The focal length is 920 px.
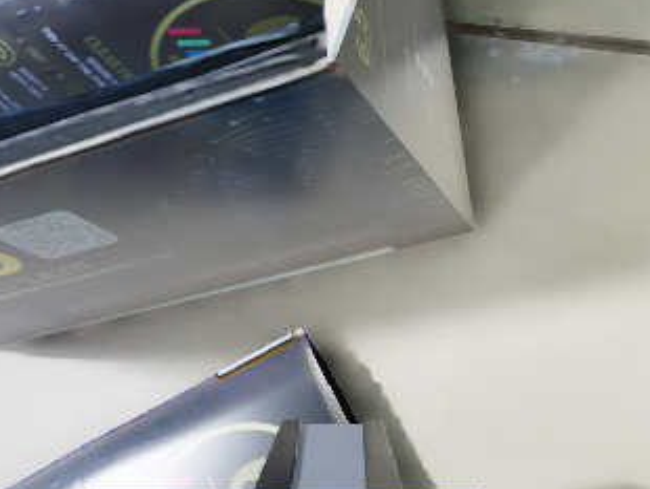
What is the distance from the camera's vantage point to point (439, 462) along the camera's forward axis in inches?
9.17

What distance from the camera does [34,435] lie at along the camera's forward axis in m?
0.29

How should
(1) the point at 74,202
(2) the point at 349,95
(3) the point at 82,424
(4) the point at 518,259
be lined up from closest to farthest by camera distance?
(2) the point at 349,95
(1) the point at 74,202
(4) the point at 518,259
(3) the point at 82,424

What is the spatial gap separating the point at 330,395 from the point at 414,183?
0.199 ft

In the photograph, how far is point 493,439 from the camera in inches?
9.02

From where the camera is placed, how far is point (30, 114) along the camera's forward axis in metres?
0.21

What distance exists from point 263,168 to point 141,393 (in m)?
0.10

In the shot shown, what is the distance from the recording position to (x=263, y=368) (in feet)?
0.83

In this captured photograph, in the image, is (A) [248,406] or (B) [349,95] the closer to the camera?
(B) [349,95]

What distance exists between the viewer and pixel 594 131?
0.807 feet

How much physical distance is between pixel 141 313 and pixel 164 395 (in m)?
0.03

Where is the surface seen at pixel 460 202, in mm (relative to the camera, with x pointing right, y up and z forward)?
(36, 11, 242)

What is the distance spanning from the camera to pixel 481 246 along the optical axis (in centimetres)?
24.8

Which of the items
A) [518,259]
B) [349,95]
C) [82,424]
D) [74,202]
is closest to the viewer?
[349,95]

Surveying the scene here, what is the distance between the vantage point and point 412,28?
0.773ft

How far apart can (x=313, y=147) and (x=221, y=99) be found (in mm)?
28

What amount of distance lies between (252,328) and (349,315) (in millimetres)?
31

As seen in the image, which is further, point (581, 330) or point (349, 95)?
point (581, 330)

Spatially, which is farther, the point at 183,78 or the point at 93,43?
the point at 93,43

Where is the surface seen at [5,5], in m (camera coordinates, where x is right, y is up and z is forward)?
(-0.078, 0.058, 0.226)

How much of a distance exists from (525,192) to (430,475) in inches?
3.14

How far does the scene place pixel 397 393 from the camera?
0.24 metres

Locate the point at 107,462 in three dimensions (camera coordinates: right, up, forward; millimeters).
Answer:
(-62, -62, 262)
